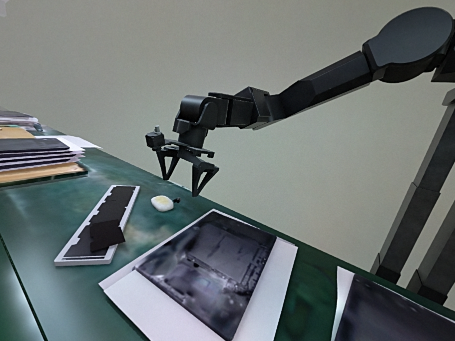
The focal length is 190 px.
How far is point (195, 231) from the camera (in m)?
0.372
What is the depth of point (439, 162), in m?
0.481
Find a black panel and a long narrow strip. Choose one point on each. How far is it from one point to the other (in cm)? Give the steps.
Black panel: pixel (187, 272), depth: about 27.5 cm
Long narrow strip: pixel (79, 249), depth: about 29.6 cm
Difference across the image: about 17.6 cm
Depth difference = 29.6 - 27.5 = 2.1 cm
Distance = sqrt(difference across the image^2 + depth difference^2) = sqrt(17.6^2 + 2.1^2) = 17.7 cm
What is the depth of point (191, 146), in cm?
38.9
